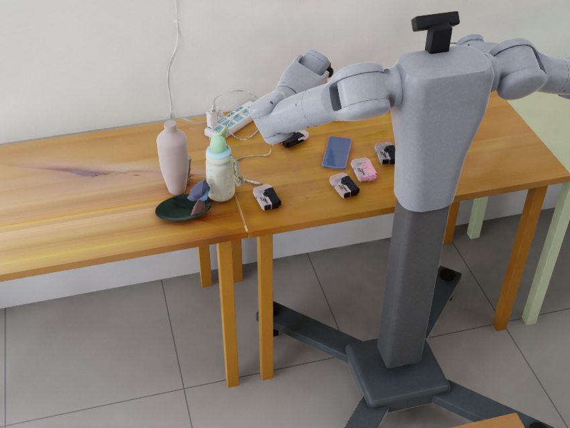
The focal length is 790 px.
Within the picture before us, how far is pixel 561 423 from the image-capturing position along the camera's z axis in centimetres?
263.5

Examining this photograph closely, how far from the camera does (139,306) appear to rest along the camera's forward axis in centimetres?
300.7

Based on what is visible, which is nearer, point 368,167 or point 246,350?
point 368,167

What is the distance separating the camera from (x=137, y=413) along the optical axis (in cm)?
264.7

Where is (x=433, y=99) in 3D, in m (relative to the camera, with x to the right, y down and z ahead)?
(0.343, -0.265, 1.835)

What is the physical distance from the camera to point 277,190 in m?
2.359

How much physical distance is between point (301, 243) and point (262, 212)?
931mm

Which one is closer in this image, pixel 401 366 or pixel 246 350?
pixel 401 366

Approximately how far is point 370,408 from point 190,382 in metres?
0.644

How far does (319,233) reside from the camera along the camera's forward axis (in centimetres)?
318.3

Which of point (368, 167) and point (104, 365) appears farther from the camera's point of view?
point (104, 365)

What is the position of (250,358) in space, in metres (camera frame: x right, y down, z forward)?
(-0.122, 0.515, 2.827)

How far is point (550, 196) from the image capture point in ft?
11.172

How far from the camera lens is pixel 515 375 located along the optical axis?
2780mm

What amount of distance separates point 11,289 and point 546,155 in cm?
195.7

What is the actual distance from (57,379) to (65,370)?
0.141 ft

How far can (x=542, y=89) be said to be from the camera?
1.980 meters
